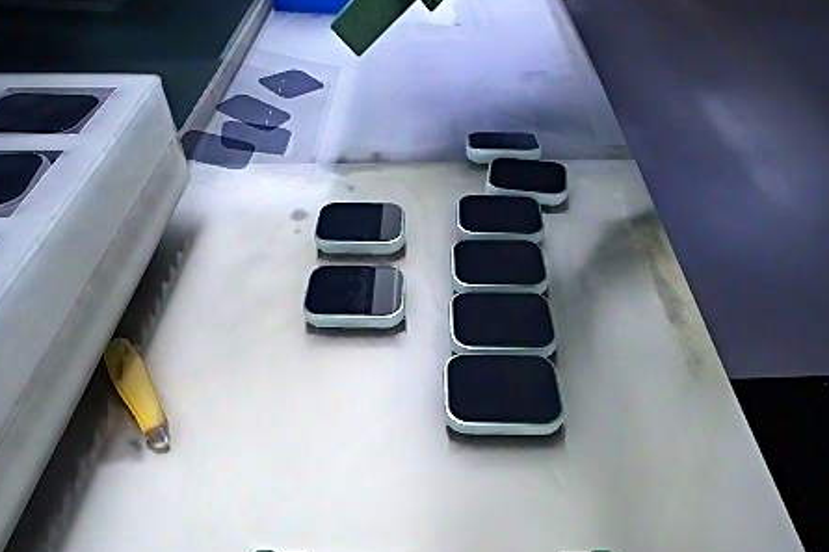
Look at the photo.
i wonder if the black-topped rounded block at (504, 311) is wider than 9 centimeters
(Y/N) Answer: N
